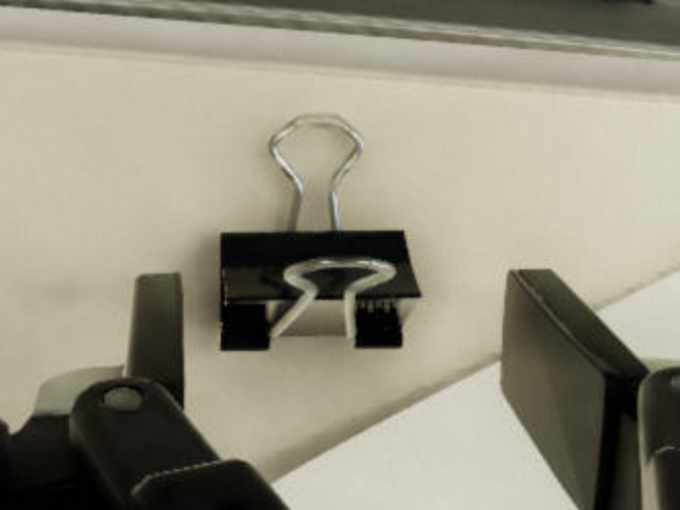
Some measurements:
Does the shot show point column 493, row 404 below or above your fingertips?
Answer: In the shot, point column 493, row 404 is below the fingertips.
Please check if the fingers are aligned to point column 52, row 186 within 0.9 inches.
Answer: Nope
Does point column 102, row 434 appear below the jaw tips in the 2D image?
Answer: Yep.
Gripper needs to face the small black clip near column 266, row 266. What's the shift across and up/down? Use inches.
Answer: 0.4 inches to the left and 0.2 inches up, then it's aligned.
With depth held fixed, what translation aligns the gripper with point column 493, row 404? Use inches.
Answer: The offset is 1.3 inches to the right and 1.0 inches down.
